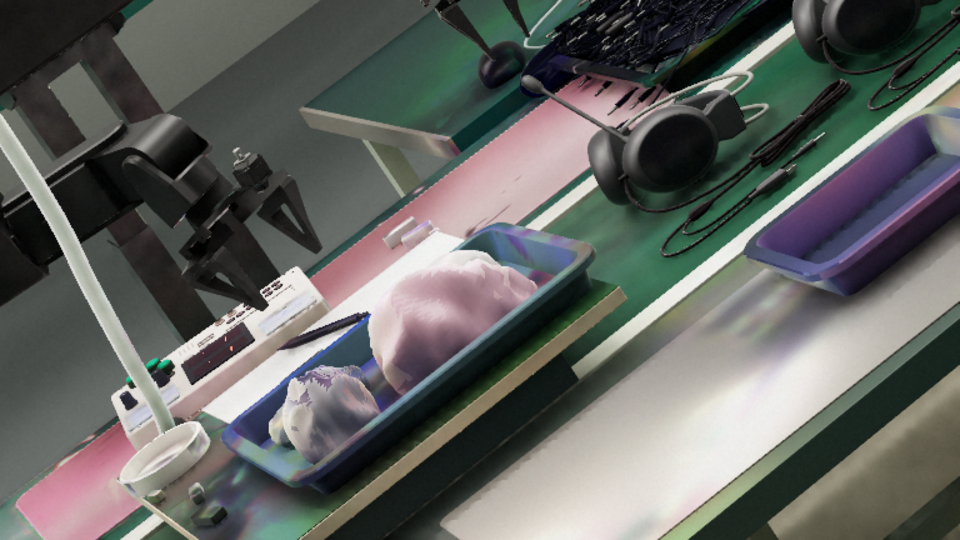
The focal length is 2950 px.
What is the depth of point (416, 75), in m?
3.834
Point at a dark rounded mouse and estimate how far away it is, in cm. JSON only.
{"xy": [508, 49], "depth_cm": 356.3}
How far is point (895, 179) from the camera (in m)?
2.547
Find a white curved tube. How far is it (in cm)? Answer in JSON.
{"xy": [74, 261], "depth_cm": 286.0}
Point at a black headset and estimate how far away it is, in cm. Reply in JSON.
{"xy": [615, 155], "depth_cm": 288.4}
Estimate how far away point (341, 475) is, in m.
2.518
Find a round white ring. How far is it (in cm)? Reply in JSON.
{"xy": [146, 475], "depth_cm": 279.9}
